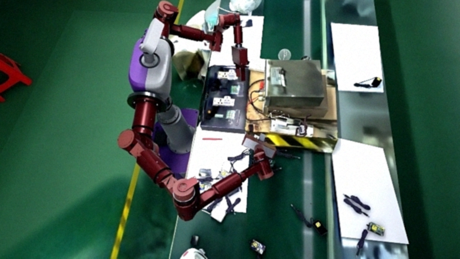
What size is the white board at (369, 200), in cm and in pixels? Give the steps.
True span ≈ 49.1 cm
Edges: (363, 143), (374, 240)
Span in the image = √((374 − 363)² + (240 − 143)²) = 98 px
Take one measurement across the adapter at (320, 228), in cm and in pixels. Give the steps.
True span ≈ 7.6 cm
Edges: (314, 220), (324, 233)
Span in the image = √((324 − 314)² + (233 − 220)²) = 16 px
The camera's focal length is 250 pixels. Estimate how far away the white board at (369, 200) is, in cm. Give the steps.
Depth = focal length × true span ÷ span in the image = 250 × 49.1 ÷ 98 = 125.3 cm
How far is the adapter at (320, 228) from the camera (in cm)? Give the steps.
Depth = focal length × true span ÷ span in the image = 250 × 7.6 ÷ 16 = 118.8 cm
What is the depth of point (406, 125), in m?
2.291
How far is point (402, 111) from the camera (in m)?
2.349
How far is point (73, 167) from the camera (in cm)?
228.0
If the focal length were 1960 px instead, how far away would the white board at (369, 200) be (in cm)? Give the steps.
Depth = focal length × true span ÷ span in the image = 1960 × 49.1 ÷ 98 = 982.0 cm
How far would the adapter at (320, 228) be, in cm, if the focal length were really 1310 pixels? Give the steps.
Depth = focal length × true span ÷ span in the image = 1310 × 7.6 ÷ 16 = 622.2 cm
